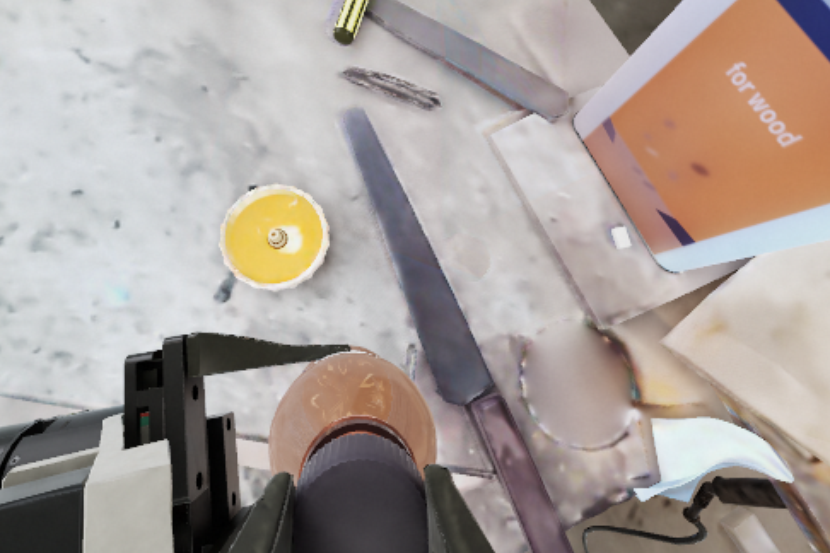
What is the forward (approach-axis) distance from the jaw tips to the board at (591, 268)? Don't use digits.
twenty-seven centimetres
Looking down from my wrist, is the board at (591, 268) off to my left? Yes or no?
no
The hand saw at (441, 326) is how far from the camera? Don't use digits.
thirty-six centimetres
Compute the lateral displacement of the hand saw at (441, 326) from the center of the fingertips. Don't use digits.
eight centimetres right
